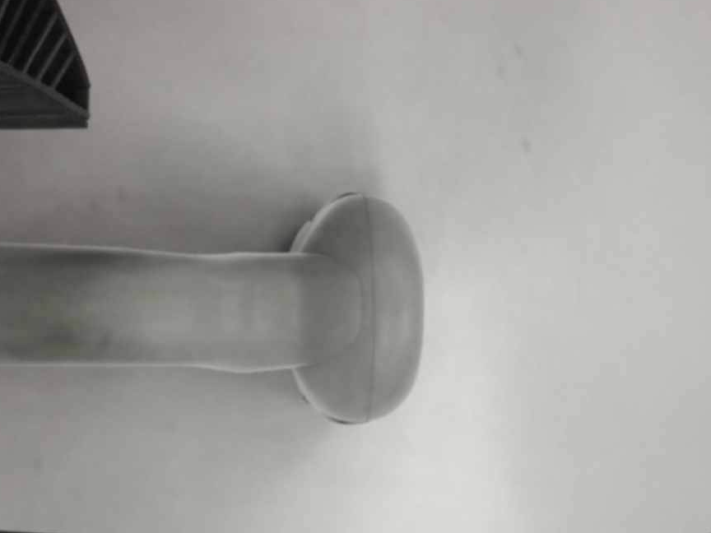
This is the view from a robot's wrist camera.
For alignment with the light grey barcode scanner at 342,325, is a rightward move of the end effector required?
Yes

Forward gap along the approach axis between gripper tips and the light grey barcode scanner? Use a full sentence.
The approach-axis offset between the TCP and the light grey barcode scanner is 7.5 cm.

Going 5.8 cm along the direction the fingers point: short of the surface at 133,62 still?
Yes

